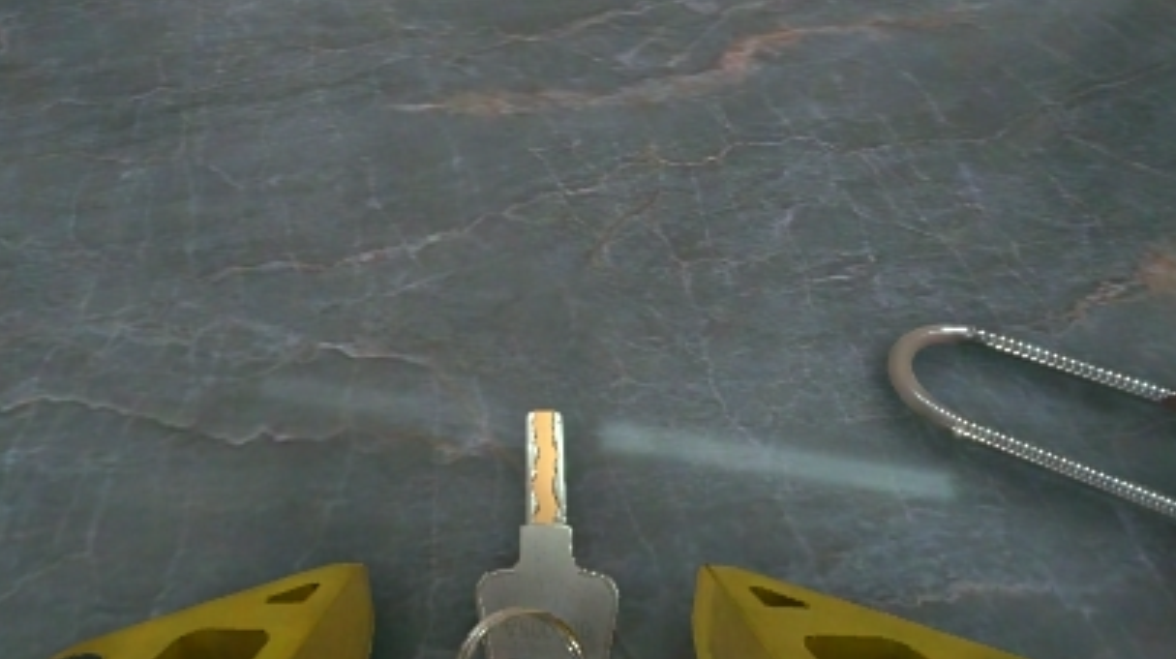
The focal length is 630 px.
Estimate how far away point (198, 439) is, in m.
0.122
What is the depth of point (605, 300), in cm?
13.8
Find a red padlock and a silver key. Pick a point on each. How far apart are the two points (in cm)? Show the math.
Red padlock: pixel (1090, 477), depth ≈ 10.2 cm
Silver key: pixel (529, 628), depth ≈ 10.1 cm
Gap across the image ≈ 9.4 cm
Depth gap = 10.2 - 10.1 = 0.1 cm
Total distance = √(gap across the image² + depth gap²) = √(9.4² + 0.1²) = 9.4 cm
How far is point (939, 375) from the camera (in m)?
0.126
